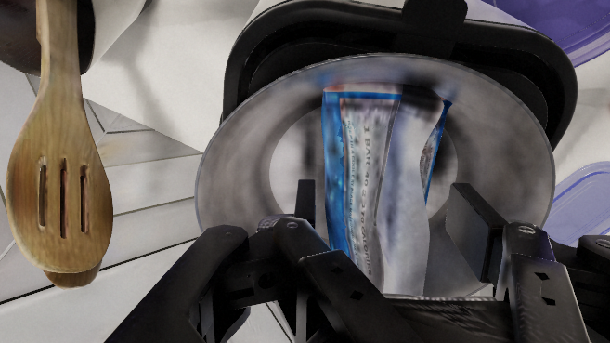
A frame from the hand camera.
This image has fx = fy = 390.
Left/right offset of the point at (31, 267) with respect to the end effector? left by 23 cm
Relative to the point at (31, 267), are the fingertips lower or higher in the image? higher
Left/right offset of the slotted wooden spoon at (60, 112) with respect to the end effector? left by 18 cm
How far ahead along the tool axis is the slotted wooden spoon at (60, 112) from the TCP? 8 cm
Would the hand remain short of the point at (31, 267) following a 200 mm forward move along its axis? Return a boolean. false
